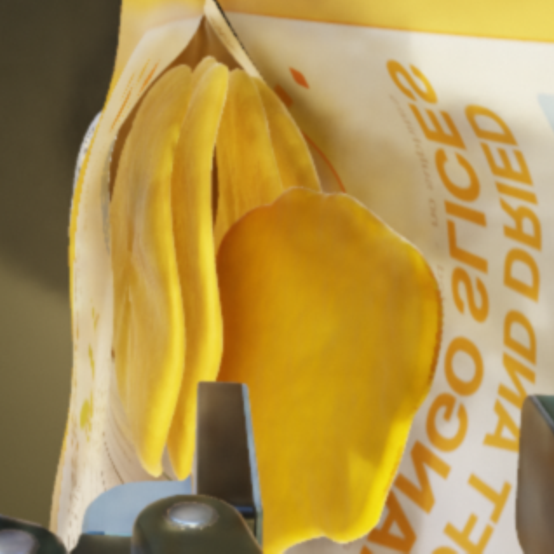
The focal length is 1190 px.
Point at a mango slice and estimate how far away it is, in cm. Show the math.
Location: (145, 323)
Edge pixels: (143, 468), (152, 87)
Apparent size = sqrt((152 - 143)^2 + (468 - 87)^2) = 381 px
Real size ≈ 7.6 cm
Distance = focal length * real size / apparent size = 1190 * 7.6 / 381 = 23.7 cm
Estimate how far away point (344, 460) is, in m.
0.181
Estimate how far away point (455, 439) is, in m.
0.201
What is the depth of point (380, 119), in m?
0.210
